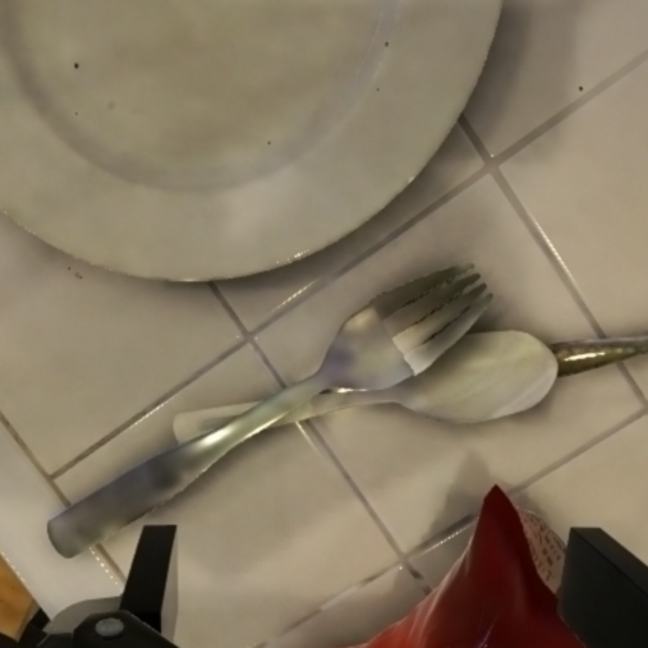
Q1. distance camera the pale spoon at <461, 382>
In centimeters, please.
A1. 28.3

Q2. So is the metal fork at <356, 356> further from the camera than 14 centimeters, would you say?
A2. yes

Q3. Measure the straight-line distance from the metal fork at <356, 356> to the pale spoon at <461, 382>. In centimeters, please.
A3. 4.1

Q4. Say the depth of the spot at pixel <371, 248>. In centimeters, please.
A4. 28.5

